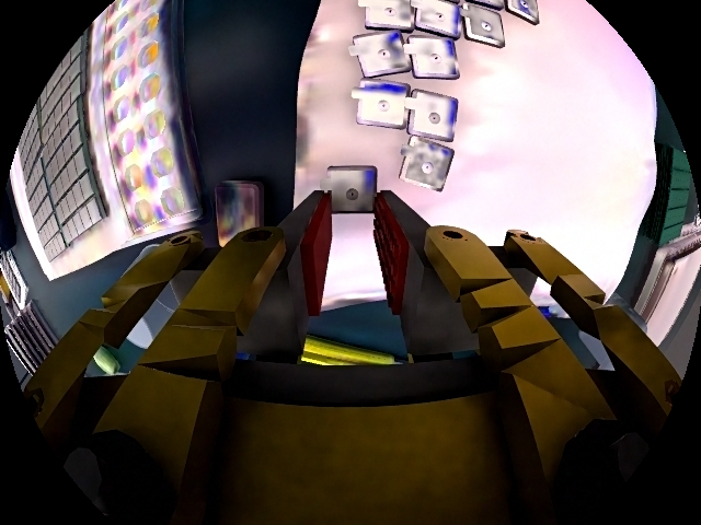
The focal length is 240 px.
distance the spotted white tray at (163, 141) to the spot at (420, 36) ... 16.1 cm
farther from lens, the spot at (113, 257) or the white square tile at (390, 108) ... the spot at (113, 257)
the spotted white tray at (163, 141) camera depth ... 11.4 cm
extra depth of the spot at (372, 333) over the spot at (344, 283) ... 6.5 cm
Euclidean distance the white square tile at (390, 108) to the spot at (174, 69) ... 14.4 cm
proximity winner the spot at (111, 255) vs the spot at (420, 36) ... the spot at (420, 36)
lens-to-spot at (174, 69) distance ... 9.1 cm
